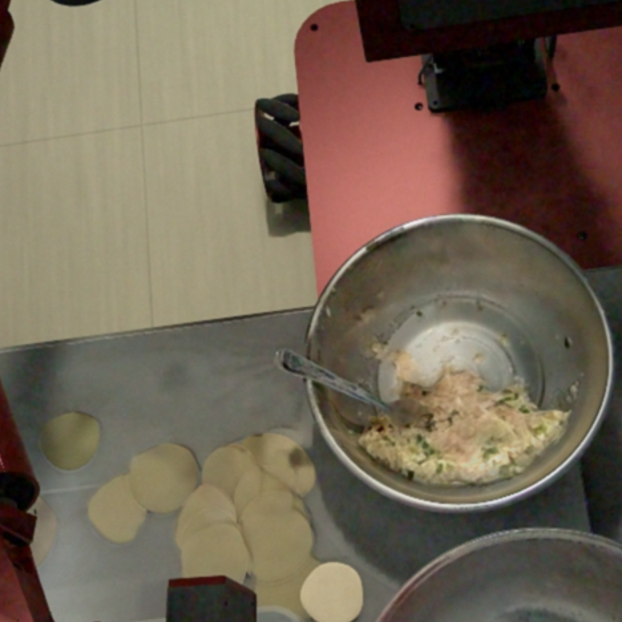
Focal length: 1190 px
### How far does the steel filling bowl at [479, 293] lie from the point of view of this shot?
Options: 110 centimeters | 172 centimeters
110 centimeters

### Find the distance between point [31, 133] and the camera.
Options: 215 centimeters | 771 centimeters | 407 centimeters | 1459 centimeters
215 centimeters

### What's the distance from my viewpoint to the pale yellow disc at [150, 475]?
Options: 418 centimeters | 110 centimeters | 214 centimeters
110 centimeters

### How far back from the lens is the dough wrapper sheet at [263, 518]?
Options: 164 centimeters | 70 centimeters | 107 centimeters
107 centimeters

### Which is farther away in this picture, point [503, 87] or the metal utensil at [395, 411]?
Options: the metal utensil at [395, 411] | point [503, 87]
point [503, 87]

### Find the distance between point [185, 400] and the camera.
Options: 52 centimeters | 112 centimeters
112 centimeters

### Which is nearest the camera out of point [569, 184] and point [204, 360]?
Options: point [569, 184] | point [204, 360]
point [204, 360]

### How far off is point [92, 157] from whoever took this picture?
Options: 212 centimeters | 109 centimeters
212 centimeters

